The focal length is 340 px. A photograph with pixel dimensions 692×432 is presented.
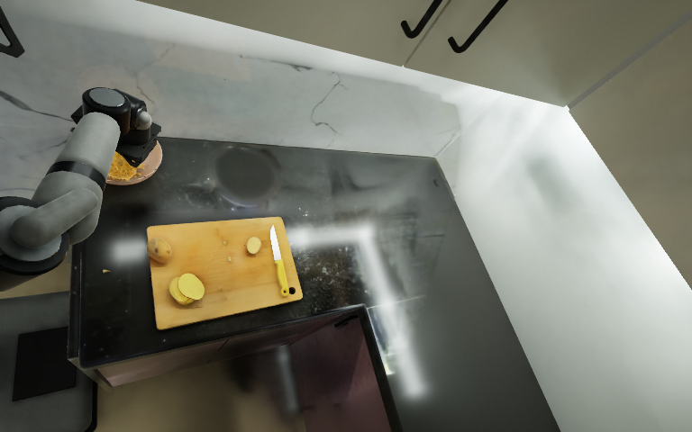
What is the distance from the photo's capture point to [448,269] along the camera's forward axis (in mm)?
1163

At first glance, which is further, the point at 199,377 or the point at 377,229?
the point at 199,377

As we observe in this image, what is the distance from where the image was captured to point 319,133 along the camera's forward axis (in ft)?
3.569

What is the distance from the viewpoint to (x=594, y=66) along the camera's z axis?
586 mm

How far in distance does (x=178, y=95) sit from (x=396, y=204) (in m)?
0.742

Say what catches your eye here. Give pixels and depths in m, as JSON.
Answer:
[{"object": "knife", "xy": [282, 283], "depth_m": 0.850}, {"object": "light brown whole potato", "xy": [159, 249], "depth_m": 0.734}, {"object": "wooden cutting board", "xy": [226, 281], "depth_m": 0.802}]

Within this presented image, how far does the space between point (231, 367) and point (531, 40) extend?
1553mm

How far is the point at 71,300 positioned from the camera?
674 millimetres

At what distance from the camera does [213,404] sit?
139.0 centimetres

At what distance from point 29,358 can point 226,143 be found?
3.044ft

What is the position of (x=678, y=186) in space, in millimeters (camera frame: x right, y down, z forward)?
(538, -47, 549)

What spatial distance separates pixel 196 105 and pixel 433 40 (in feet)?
2.118

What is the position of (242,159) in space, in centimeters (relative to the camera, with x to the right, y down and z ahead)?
(-30.4, -16.6, 100.1)

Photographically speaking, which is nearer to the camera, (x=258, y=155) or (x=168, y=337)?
(x=168, y=337)

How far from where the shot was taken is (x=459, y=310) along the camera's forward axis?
109.9 cm

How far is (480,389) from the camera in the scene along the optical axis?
0.988m

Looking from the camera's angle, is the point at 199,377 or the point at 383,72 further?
the point at 199,377

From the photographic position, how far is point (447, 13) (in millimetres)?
408
